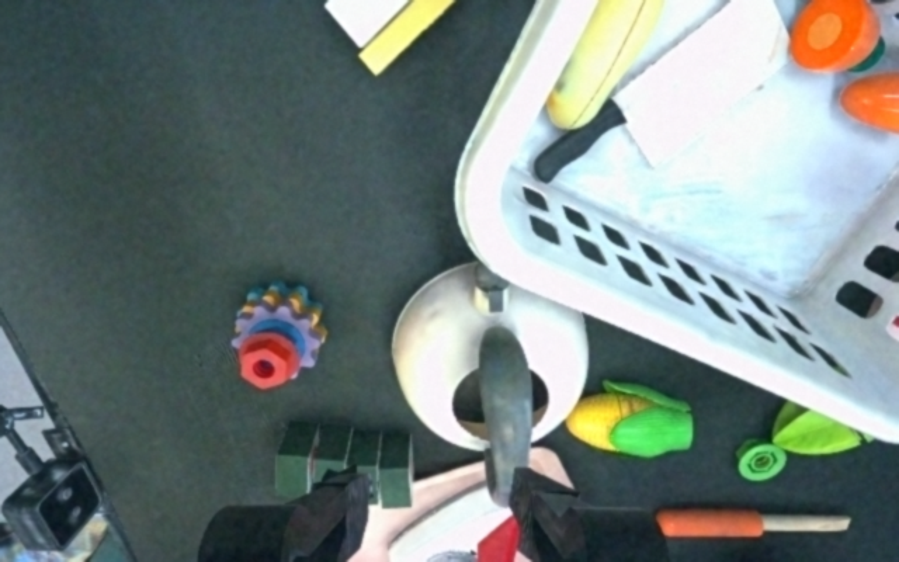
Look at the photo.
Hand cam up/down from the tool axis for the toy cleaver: up
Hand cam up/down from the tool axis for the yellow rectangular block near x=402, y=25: up
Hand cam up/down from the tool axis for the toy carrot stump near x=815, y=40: up
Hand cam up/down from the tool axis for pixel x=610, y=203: up
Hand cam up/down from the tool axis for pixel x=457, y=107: up
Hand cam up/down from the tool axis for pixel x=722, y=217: up
